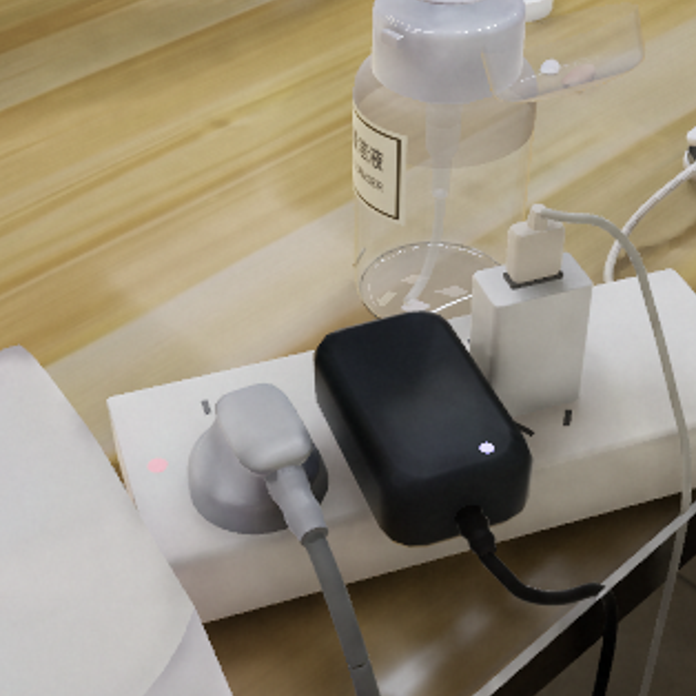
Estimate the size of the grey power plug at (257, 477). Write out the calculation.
True span ≈ 3.9 cm
Edge pixels: (257, 384), (257, 534)
Span in the image = 534 − 384 = 150 px
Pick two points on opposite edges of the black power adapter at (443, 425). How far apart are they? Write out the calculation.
True span ≈ 4.2 cm
Edge pixels: (352, 472), (498, 398)
Span in the image = √((498 − 352)² + (472 − 398)²) = 164 px
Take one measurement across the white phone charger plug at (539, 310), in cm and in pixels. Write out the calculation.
True span ≈ 3.2 cm
Edge pixels: (472, 307), (589, 313)
Span in the image = √((589 − 472)² + (313 − 307)²) = 117 px
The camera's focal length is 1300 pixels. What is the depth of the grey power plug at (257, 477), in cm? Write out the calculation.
Distance from the camera = focal length × true span / span in the image = 1300 × 3.9 / 150 = 33.8 cm
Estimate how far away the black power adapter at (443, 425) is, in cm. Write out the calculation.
Distance from the camera = focal length × true span / span in the image = 1300 × 4.2 / 164 = 33.3 cm
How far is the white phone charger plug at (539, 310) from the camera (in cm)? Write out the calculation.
Distance from the camera = focal length × true span / span in the image = 1300 × 3.2 / 117 = 35.6 cm
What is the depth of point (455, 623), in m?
0.35
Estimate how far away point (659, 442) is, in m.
0.36
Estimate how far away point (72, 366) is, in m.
0.43
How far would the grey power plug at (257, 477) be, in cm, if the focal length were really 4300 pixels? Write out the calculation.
Distance from the camera = focal length × true span / span in the image = 4300 × 3.9 / 150 = 111.8 cm
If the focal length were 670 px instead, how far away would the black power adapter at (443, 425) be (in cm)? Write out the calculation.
Distance from the camera = focal length × true span / span in the image = 670 × 4.2 / 164 = 17.2 cm
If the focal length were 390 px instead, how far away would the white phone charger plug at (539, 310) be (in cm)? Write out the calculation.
Distance from the camera = focal length × true span / span in the image = 390 × 3.2 / 117 = 10.7 cm
